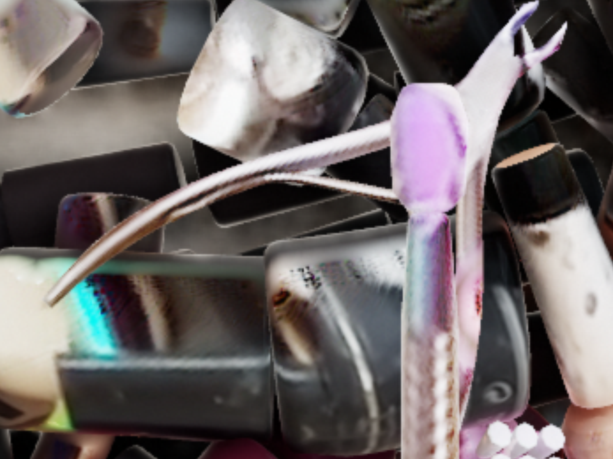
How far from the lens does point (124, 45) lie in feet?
0.74

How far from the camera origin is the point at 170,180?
229 millimetres

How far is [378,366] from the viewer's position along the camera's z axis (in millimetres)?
188

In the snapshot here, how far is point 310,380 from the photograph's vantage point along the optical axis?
18.8 cm

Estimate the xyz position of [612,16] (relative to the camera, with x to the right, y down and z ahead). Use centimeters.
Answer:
(5.4, -3.7, 19.7)

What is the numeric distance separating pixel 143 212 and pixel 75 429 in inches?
1.54

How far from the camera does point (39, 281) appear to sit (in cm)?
19.7

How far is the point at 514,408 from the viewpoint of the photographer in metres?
0.20

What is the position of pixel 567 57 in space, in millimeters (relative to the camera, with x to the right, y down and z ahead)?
(49, -32, 208)

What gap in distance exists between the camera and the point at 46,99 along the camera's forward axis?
21.7 cm

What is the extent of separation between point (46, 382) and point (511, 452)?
0.258 feet

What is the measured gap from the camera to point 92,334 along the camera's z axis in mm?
192

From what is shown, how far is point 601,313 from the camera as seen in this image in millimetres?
192

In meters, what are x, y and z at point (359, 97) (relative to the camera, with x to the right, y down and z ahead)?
(0.010, -0.024, 0.203)
